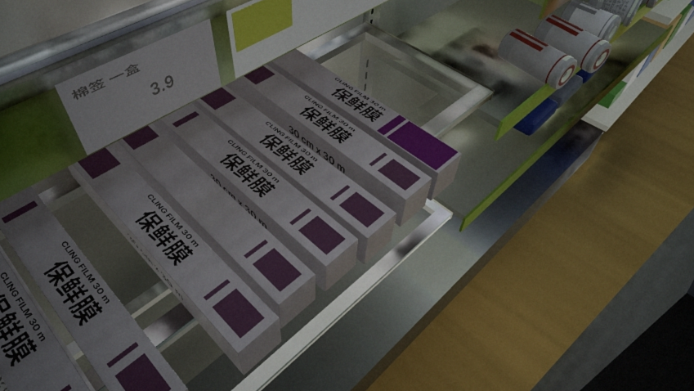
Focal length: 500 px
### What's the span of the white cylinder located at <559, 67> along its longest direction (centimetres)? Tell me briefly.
Roughly 11.8 cm at its longest.

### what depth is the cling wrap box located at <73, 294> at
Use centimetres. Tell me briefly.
The cling wrap box located at <73, 294> sits about 40.4 cm away.

